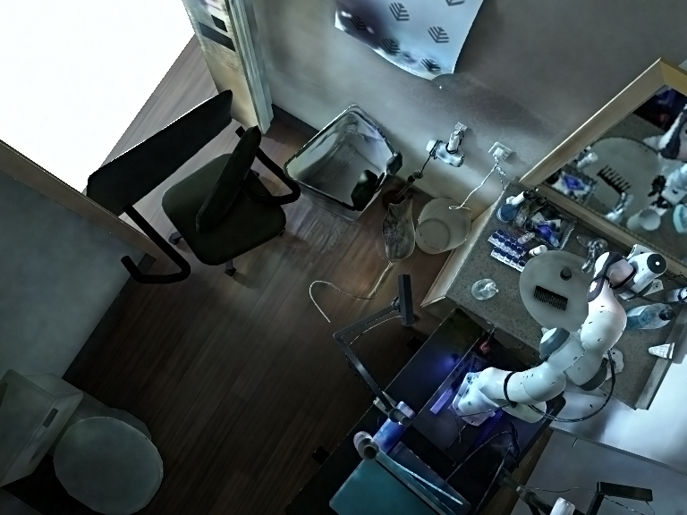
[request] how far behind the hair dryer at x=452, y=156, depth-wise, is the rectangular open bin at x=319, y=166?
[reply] approx. 57 centimeters
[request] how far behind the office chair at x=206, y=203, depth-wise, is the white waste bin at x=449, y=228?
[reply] approx. 65 centimeters
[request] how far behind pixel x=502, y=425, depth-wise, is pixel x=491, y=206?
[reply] approx. 39 centimeters
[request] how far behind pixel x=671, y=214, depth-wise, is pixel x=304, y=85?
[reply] approx. 76 centimeters
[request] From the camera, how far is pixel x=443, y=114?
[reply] approx. 228 centimeters
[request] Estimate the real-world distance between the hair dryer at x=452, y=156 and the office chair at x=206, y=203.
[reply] approx. 112 centimeters
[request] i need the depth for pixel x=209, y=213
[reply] approx. 267 centimeters
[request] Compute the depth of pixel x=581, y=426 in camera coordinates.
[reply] approx. 268 centimeters
